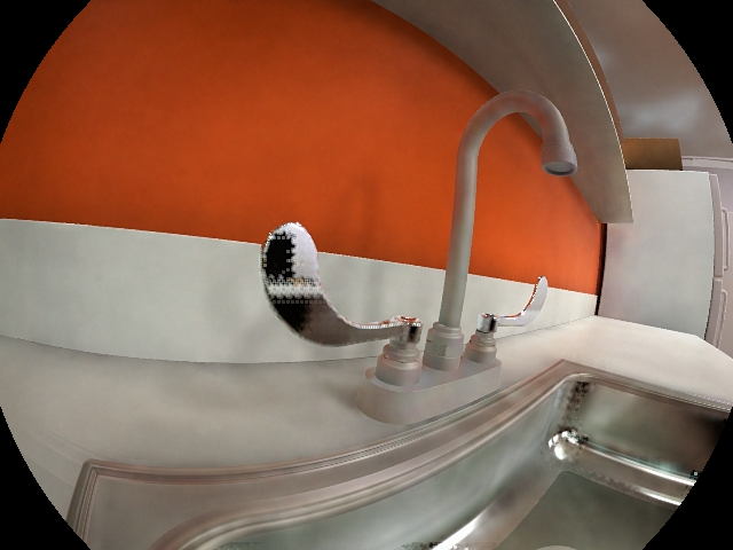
[request] Do you think point 182,421 or point 378,71 is closer to the camera?
[reply] Point 182,421.
[request] Point 79,259 vs point 487,78, which is nearer the lens?
[reply] Point 79,259.
[request] Is the faucet spout @ 561,154 less than 7 inches away from where the picture was taken?
[reply] Yep.
[request] Distance of the faucet handle @ 307,307 from the lens?
[reply] Approx. 4.7 inches.
[request] What depth would a depth sensor at the camera report for point 226,141?
[reply] Approx. 7.6 inches.
[request] Judging by depth only, is point 212,32 nearer to the viewer than point 344,337?
[reply] Nope.
